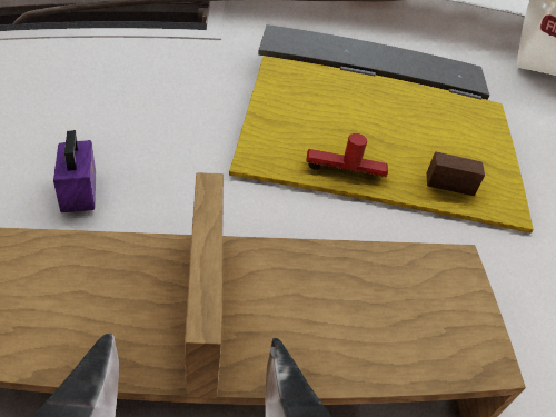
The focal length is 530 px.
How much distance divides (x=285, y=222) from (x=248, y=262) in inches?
2.85

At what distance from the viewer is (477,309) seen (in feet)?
0.526

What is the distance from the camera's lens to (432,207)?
249 mm

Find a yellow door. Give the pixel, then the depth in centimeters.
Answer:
(437,145), 28.0 centimeters

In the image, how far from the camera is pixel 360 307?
0.511ft

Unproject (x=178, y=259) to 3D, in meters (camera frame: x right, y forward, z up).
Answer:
(-0.031, 0.161, -0.016)

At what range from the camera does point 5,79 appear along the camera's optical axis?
30.3cm

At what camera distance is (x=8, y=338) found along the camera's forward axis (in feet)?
0.430

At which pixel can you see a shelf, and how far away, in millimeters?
(50,316), 139 millimeters

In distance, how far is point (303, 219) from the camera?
0.237 metres

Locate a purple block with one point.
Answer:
(82, 165)

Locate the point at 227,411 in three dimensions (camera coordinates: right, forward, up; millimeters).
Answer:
(-16, 165, -67)

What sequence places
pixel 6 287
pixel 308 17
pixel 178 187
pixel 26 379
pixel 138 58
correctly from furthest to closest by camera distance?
pixel 308 17
pixel 138 58
pixel 178 187
pixel 6 287
pixel 26 379

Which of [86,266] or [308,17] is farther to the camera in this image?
[308,17]

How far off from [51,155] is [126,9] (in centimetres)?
25.2

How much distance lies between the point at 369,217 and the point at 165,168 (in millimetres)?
100

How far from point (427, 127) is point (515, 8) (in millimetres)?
351

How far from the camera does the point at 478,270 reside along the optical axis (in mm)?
173

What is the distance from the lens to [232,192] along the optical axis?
0.802 feet
